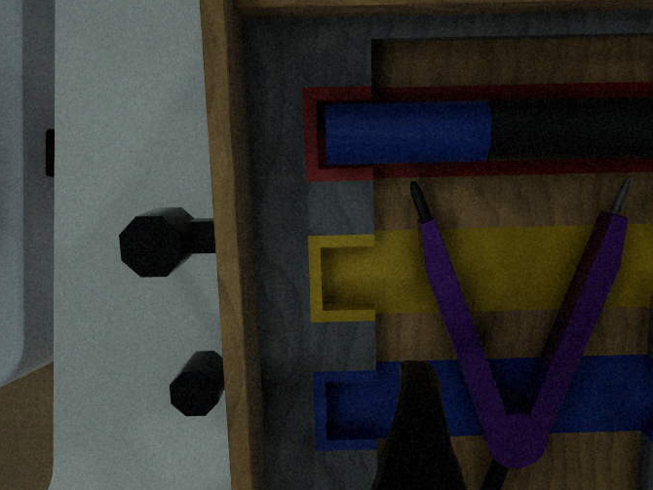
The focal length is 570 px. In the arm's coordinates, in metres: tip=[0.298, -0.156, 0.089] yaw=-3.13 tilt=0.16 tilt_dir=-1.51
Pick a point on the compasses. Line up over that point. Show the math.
Compasses: at (523, 433)
Where the gripper would land: (505, 340)
Gap right in the picture ≈ 0.003 m
Gap up in the picture ≈ -0.022 m
Picture right, in the arm's axes = (cos(yaw), sin(yaw)) = (cos(-3.13), sin(-3.13)) = (-1.000, -0.012)
Picture up, in the arm's axes = (-sin(yaw), cos(yaw)) = (0.012, -1.000)
Move = gap right * picture right + gap up * picture up = 0.003 * (-1.000, -0.012) + (-0.022) * (0.012, -1.000) = (-0.003, 0.022) m
Goal = tip + move = (0.298, -0.156) + (-0.003, 0.022) = (0.295, -0.134) m
Length of the move = sqrt((-0.003)^2 + 0.022^2) = 0.022 m
Lined up to begin with (within 0.02 m)? 0.022 >= 0.02, so no
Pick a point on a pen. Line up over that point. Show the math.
Pen: at (591, 127)
Where the gripper would land: (505, 340)
Gap right in the picture ≈ 0.015 m
Gap up in the picture ≈ 0.057 m
Picture right, in the arm's axes = (cos(yaw), sin(yaw)) = (cos(-3.13), sin(-3.13)) = (-1.000, -0.012)
Picture up, in the arm's axes = (-sin(yaw), cos(yaw)) = (0.012, -1.000)
Move = gap right * picture right + gap up * picture up = 0.015 * (-1.000, -0.012) + 0.057 * (0.012, -1.000) = (-0.014, -0.057) m
Goal = tip + move = (0.298, -0.156) + (-0.014, -0.057) = (0.284, -0.213) m
Length of the move = sqrt((-0.014)^2 + (-0.057)^2) = 0.059 m
Lined up to begin with (within 0.02 m)? 0.059 >= 0.02, so no
